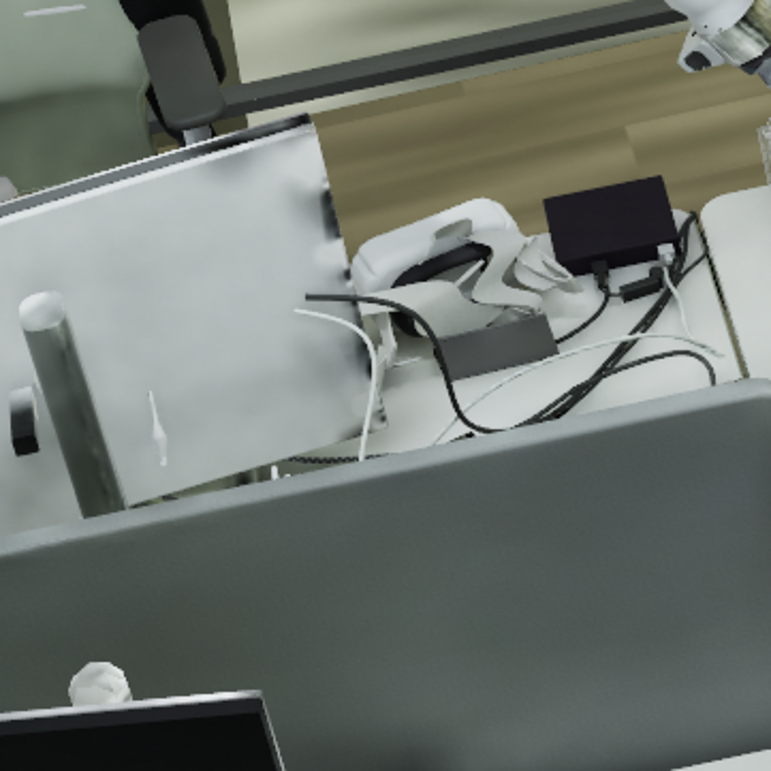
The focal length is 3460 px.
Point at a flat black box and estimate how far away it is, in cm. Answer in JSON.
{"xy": [588, 231], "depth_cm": 364.0}
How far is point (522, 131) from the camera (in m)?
5.112
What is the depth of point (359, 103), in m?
5.234
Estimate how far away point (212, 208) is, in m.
3.128
